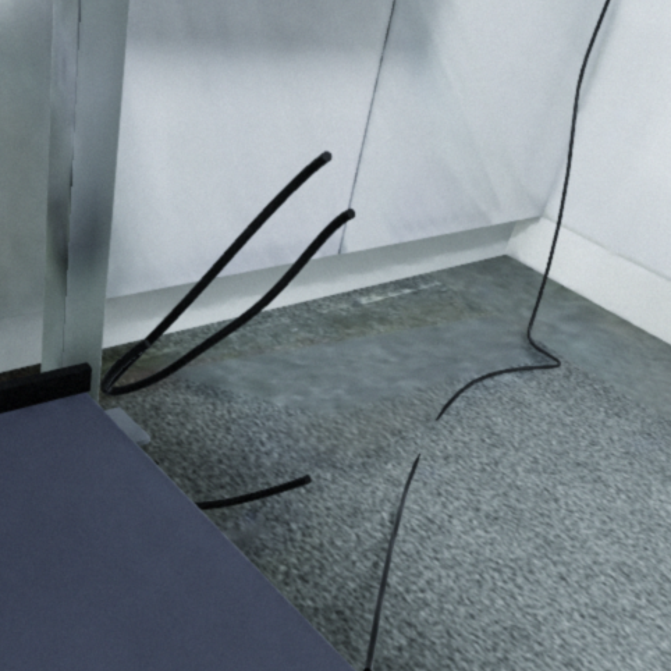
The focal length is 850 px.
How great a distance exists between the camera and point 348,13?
3.922 ft

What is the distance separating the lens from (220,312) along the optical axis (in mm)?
1385

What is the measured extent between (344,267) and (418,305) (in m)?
0.161

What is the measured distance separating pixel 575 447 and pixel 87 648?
0.907 metres

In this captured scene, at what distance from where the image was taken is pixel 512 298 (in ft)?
5.616

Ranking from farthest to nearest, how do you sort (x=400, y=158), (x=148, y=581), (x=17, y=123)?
(x=400, y=158) → (x=17, y=123) → (x=148, y=581)

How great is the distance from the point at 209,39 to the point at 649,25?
36.49 inches

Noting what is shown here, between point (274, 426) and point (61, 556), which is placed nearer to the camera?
point (61, 556)

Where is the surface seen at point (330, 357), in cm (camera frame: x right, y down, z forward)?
(-0.8, 3.6, 136.4)

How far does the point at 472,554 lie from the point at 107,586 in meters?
0.550

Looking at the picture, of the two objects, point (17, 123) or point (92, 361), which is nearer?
point (92, 361)

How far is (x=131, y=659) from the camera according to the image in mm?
533

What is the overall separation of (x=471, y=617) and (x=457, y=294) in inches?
33.54

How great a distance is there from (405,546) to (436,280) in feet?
2.638

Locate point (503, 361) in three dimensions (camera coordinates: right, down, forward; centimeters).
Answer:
(29.1, 4.6, 147.0)

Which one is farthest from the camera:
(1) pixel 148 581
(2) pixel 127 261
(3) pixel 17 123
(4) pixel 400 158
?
(4) pixel 400 158

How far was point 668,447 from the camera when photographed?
1328 mm

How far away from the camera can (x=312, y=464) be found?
3.643 feet

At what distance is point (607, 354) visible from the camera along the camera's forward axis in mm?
1577

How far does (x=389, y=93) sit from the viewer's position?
4.352 feet

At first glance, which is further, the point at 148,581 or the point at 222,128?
the point at 222,128

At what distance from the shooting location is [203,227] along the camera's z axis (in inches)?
47.29

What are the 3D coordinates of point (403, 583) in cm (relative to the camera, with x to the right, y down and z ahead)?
(7.7, 28.4, 94.9)
